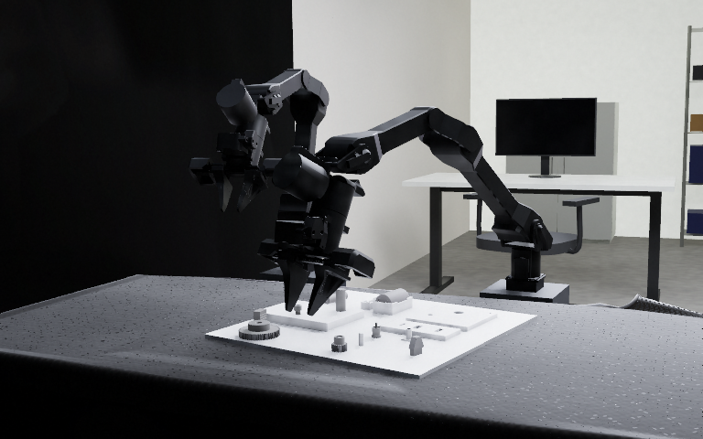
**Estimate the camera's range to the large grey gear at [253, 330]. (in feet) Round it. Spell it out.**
four feet

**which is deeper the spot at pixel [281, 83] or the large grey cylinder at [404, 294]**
the spot at pixel [281, 83]

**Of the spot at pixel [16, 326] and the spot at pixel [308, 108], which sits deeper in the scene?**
the spot at pixel [308, 108]

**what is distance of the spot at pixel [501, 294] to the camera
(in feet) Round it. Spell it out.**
five feet

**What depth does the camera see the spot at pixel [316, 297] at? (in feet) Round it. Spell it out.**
four feet

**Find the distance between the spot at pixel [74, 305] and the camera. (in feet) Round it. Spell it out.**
five feet

